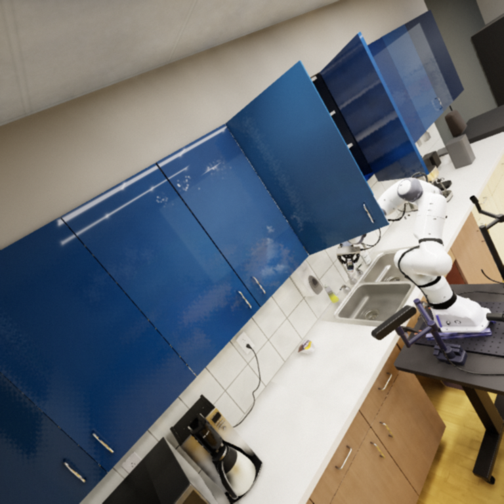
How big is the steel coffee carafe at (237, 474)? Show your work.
Actual size ≈ 20.9 cm
Edges: (219, 449), (248, 489)
Size in pixels = √((248 - 219)² + (489 - 449)²) = 49 px
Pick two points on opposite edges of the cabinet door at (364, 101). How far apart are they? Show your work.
Actual size ≈ 83.0 cm
Edges: (340, 51), (401, 178)
Size in pixels = √((401 - 340)² + (178 - 51)²) = 141 px
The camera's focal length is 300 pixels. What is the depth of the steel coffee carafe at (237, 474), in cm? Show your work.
Depth = focal length · actual size / size in pixels = 300 · 20.9 / 49 = 128.0 cm
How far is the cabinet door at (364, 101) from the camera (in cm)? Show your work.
Depth = focal length · actual size / size in pixels = 300 · 83.0 / 141 = 176.6 cm
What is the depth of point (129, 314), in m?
1.18
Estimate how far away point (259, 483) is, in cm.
135.9
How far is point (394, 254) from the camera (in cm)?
236.3
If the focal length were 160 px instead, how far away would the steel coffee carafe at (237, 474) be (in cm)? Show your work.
Depth = focal length · actual size / size in pixels = 160 · 20.9 / 49 = 68.2 cm
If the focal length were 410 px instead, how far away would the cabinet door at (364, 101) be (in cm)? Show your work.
Depth = focal length · actual size / size in pixels = 410 · 83.0 / 141 = 241.3 cm
